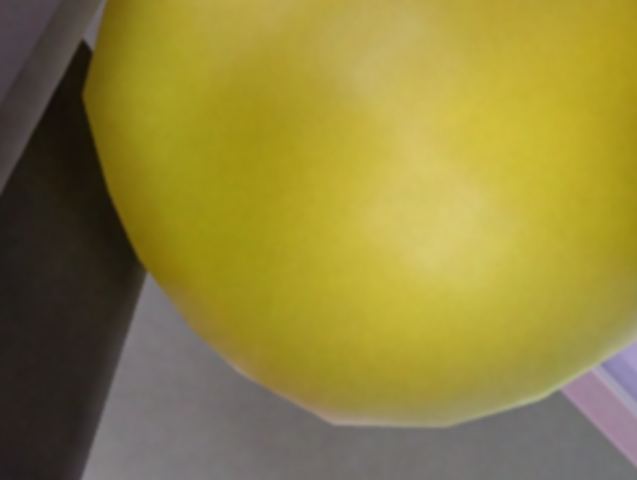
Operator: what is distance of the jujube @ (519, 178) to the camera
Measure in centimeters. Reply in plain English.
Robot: The camera sees the jujube @ (519, 178) at a depth of 8.1 centimeters.
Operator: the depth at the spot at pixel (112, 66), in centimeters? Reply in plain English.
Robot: From the viewpoint of this photo, the spot at pixel (112, 66) is 8.8 centimeters away.
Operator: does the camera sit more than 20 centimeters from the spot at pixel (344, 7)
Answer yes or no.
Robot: No
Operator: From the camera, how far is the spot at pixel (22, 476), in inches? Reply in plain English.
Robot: The camera is separated from the spot at pixel (22, 476) by 2.8 inches.
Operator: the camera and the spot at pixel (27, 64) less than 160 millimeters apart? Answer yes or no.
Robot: Yes
